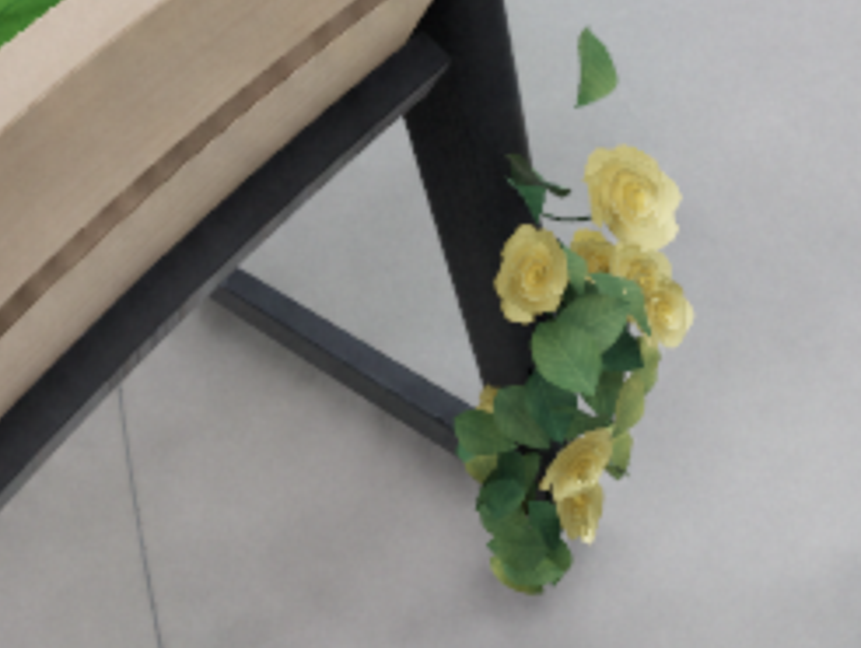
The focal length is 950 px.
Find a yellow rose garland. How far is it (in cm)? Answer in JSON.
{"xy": [642, 187], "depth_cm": 29.9}
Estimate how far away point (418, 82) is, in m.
0.27
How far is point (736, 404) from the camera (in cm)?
60.0
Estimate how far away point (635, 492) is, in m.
0.58
